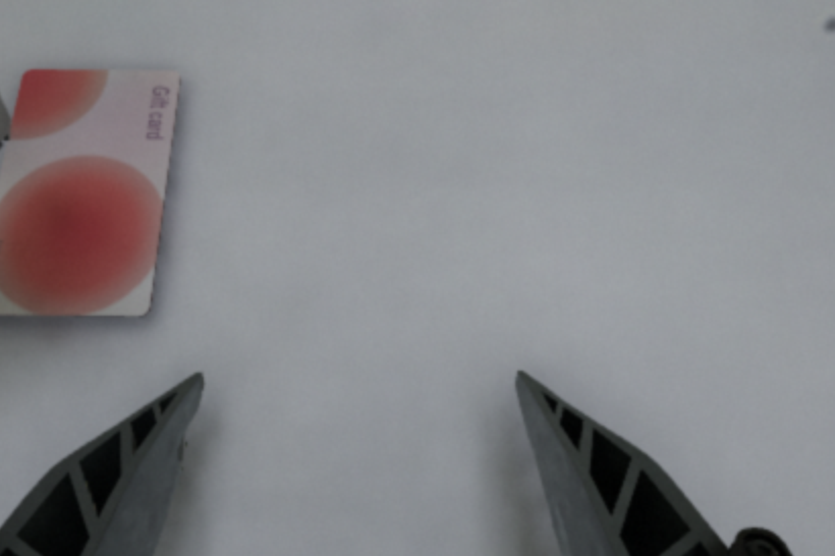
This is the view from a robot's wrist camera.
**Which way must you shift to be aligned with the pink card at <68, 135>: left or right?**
Left, judging by the image.

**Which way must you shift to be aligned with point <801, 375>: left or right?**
Right, judging by the image.

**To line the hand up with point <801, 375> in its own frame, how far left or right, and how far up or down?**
To center point <801, 375> on the tool axis, the gripper moves 12.9 cm to the right and 1.8 cm down.

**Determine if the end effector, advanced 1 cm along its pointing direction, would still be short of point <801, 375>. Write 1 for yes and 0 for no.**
1

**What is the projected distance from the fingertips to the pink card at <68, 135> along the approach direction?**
That'd be 7.7 cm.

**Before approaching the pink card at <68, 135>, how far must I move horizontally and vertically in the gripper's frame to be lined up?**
The gripper should go 9.7 cm to the left and 3.6 cm up.

